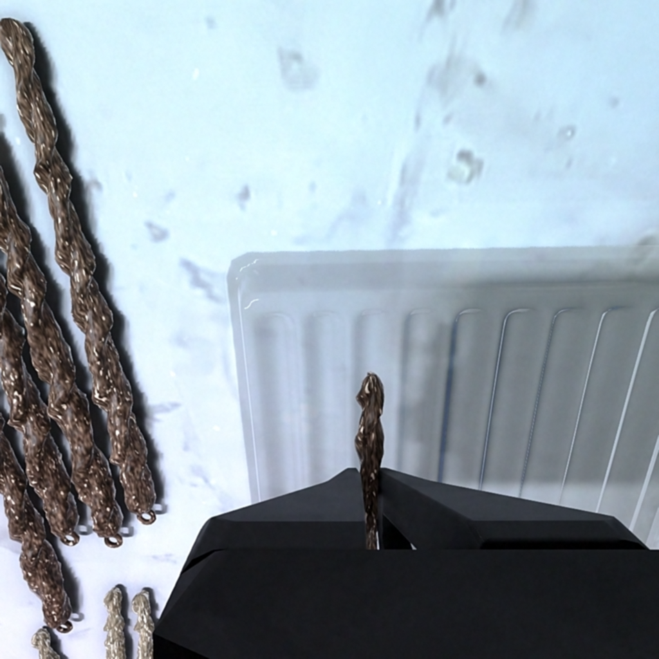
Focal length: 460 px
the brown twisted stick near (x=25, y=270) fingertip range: 11.5 cm
